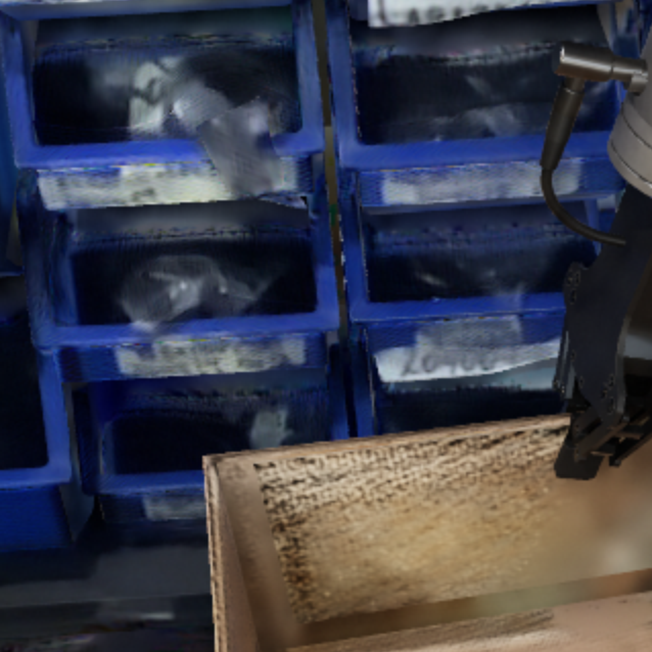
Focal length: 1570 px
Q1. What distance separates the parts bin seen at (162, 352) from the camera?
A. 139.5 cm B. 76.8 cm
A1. B. 76.8 cm

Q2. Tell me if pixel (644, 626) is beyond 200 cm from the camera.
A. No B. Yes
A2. A. No

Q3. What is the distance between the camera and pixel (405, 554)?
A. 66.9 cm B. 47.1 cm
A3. A. 66.9 cm

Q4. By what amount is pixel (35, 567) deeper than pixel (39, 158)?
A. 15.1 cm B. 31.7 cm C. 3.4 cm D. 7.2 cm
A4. A. 15.1 cm

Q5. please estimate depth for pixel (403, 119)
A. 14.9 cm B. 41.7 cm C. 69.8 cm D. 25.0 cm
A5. C. 69.8 cm

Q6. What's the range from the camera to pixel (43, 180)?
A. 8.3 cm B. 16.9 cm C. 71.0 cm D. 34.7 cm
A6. C. 71.0 cm

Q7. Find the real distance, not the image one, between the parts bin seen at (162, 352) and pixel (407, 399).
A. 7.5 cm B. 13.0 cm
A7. B. 13.0 cm

